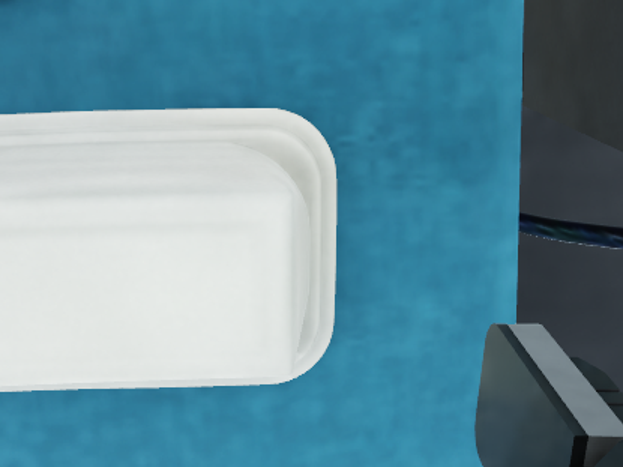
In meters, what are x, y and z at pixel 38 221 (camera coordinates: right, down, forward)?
(-0.104, -0.005, 0.370)

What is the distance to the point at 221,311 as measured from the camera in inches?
15.33

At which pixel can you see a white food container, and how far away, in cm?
(83, 222), 37.2 cm

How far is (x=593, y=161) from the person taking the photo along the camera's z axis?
42.76 inches

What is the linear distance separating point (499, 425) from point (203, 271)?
252 millimetres

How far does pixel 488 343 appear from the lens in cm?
14.9

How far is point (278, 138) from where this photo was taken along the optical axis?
1.368 feet

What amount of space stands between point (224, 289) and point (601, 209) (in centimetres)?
79.4

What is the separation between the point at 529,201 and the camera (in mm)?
1090

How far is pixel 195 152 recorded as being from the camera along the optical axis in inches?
15.90

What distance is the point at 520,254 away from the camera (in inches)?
43.51

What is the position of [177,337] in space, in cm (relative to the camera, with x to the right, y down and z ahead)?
(-5.3, 4.1, 39.0)

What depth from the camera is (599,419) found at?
0.118m

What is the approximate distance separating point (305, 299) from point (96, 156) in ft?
0.350
